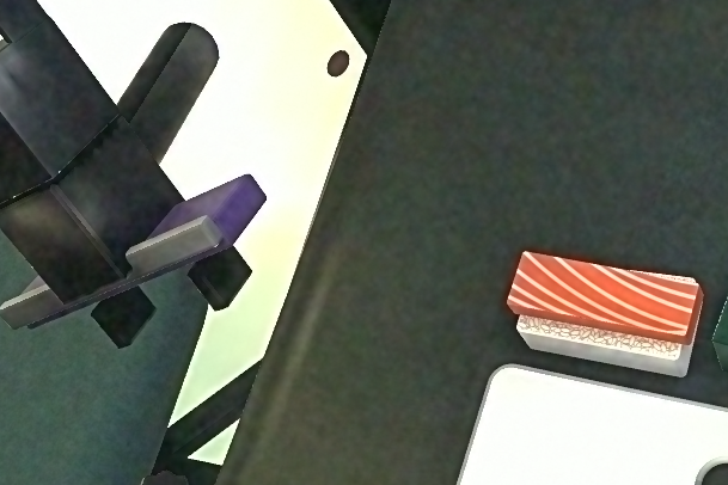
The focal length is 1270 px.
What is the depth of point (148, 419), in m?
1.013
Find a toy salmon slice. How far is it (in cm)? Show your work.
Position in the image: (634, 305)
Opposite edges: (512, 281), (697, 315)
Size in pixels = √((697 - 512)² + (315 - 281)²) = 188 px
True size ≈ 7.9 cm
Depth = focal length × true size / size in pixels = 1270 × 7.9 / 188 = 53.4 cm
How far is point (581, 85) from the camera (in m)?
0.588
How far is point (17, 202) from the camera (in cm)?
40.6
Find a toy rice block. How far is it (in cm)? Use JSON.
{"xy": [642, 349], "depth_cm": 51.1}
